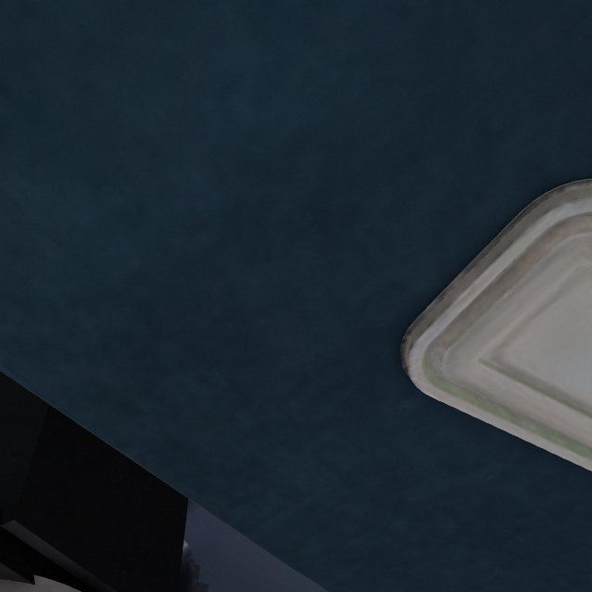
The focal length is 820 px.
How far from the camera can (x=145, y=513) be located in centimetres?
54.0

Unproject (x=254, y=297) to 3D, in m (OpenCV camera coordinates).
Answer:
(-0.017, 0.001, 0.339)

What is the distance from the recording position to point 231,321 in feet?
1.14

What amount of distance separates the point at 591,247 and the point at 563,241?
12 mm

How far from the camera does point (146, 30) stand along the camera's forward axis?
26.7cm

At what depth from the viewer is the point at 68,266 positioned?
328 mm

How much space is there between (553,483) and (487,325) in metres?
0.13

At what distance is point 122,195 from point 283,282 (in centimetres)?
7.3

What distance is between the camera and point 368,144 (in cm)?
29.4

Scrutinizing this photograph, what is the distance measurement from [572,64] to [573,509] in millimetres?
253

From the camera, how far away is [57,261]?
326 millimetres

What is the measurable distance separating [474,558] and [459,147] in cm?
26.5

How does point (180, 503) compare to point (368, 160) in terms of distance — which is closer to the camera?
point (368, 160)

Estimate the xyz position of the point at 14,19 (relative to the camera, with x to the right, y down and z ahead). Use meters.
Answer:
(-0.091, -0.089, 0.265)

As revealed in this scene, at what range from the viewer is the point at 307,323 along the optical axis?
348 millimetres

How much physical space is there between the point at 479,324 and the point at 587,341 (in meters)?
0.05

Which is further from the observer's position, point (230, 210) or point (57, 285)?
point (57, 285)

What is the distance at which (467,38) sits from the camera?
0.27 m

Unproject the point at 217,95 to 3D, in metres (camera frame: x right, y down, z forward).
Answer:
(-0.027, -0.069, 0.282)

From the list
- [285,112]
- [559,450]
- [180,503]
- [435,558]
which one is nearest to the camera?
[285,112]

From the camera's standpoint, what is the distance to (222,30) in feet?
0.88

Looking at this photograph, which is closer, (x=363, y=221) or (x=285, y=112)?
(x=285, y=112)

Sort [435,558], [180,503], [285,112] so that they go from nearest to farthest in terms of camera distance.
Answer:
1. [285,112]
2. [435,558]
3. [180,503]
